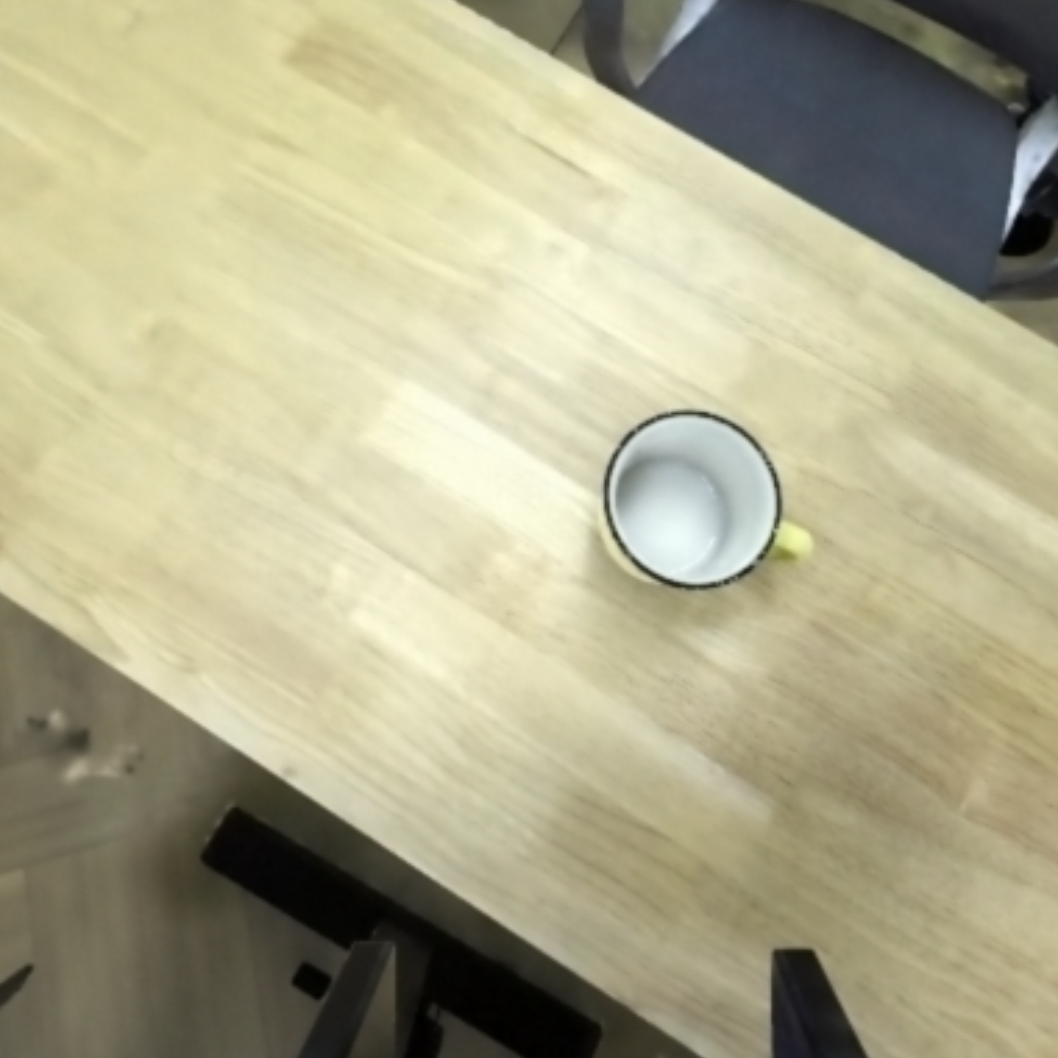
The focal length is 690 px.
Find the true width of the mug.
[a] 5 cm
[b] 10 cm
b
Work out how far the mug is from the camera's viewpoint.
[a] 44 cm
[b] 178 cm
[c] 22 cm
[d] 89 cm
a
